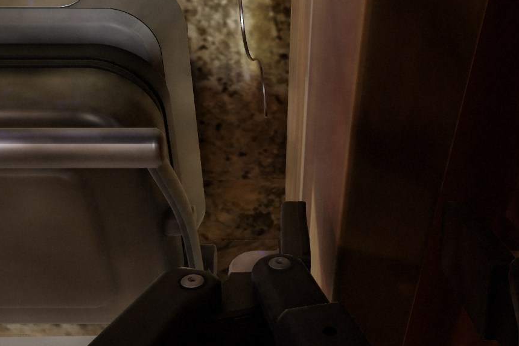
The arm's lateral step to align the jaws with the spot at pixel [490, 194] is 37mm to the right.
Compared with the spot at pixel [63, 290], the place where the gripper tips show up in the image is higher.
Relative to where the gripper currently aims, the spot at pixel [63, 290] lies 188mm to the left and 153mm down.
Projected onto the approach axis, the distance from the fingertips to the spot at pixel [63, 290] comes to 215mm.
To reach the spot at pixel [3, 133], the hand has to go left.
